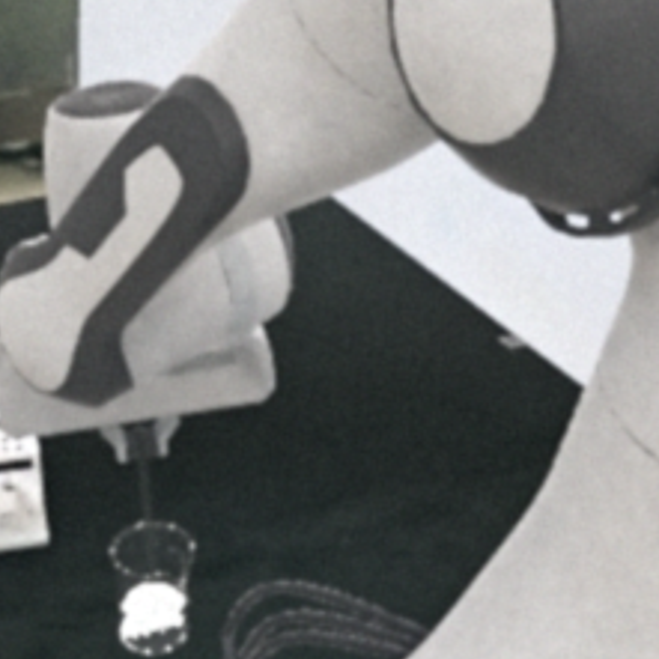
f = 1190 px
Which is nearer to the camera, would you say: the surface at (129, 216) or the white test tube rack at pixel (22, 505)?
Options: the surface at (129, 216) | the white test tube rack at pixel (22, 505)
the surface at (129, 216)
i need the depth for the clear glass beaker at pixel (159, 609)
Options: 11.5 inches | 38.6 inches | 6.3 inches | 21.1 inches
38.6 inches
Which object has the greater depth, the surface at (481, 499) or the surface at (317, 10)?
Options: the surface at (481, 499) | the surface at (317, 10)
the surface at (481, 499)
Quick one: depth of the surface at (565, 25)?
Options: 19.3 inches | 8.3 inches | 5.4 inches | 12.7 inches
12.7 inches
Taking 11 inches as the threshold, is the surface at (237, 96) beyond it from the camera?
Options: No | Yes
Yes
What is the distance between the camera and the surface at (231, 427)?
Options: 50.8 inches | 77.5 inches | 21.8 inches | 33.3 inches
50.8 inches
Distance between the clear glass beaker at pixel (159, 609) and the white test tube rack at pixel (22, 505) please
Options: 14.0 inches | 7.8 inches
7.8 inches
